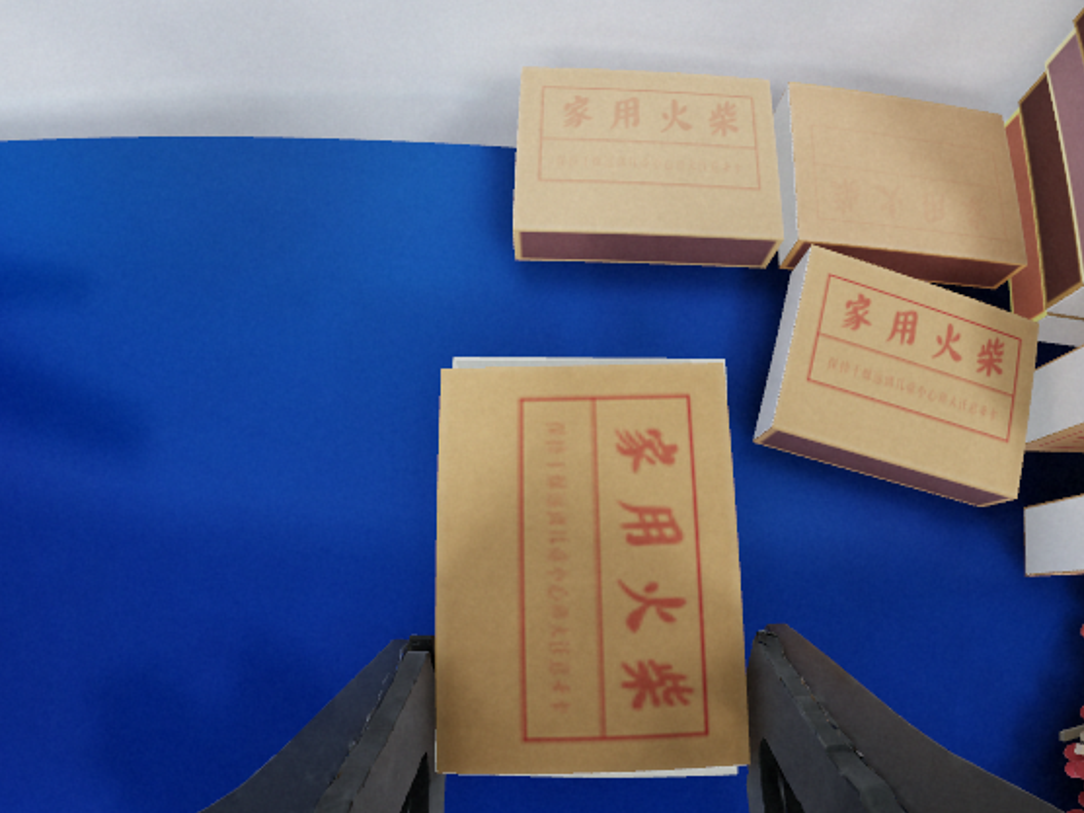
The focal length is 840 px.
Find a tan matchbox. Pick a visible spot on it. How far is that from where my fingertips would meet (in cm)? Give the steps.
Where the fingertips would meet: at (591, 675), depth ≈ 9.6 cm
Tan matchbox: at (619, 605), depth ≈ 9.5 cm
Forward = object depth − fingertip depth = 9.5 − 9.6 = -0.1 cm
Right of the fingertips ≈ 0.3 cm
Down from the fingertips ≈ -0.9 cm
Total distance = √(forward² + right² + down²) = √((-0.1)² + 0.3² + (-0.9)²) = 1.0 cm
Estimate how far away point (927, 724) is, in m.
0.145
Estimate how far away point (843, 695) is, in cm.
7.4
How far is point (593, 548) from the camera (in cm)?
9.7
